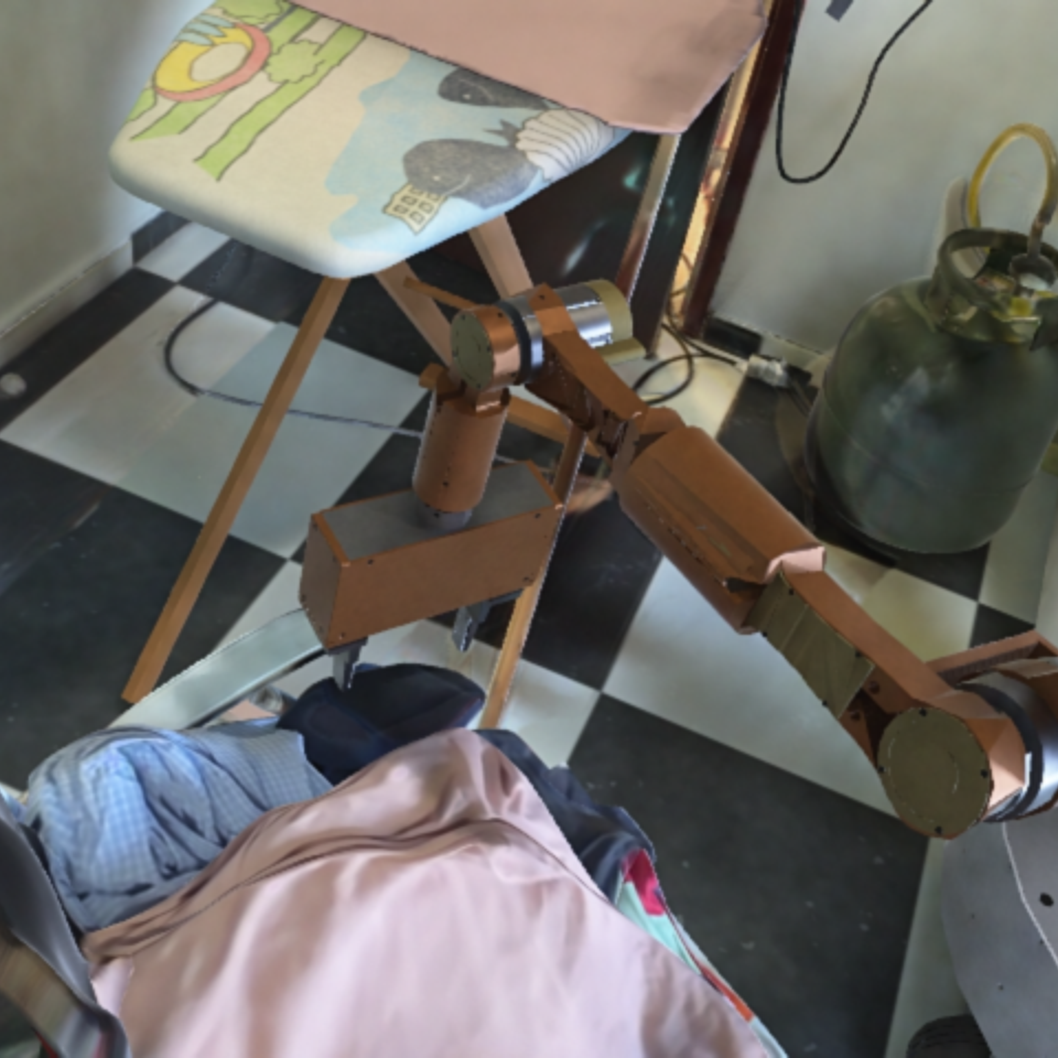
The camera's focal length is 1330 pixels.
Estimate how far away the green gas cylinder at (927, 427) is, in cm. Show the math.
True size ≈ 46.0 cm
Endpoints: (877, 539), (1017, 231)
Size in pixels = √((1017 - 877)² + (539 - 231)²) = 338 px
Depth = focal length × true size / size in pixels = 1330 × 46.0 / 338 = 181.0 cm
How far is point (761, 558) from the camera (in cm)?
61.9
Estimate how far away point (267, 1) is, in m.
1.04
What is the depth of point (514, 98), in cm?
101.6
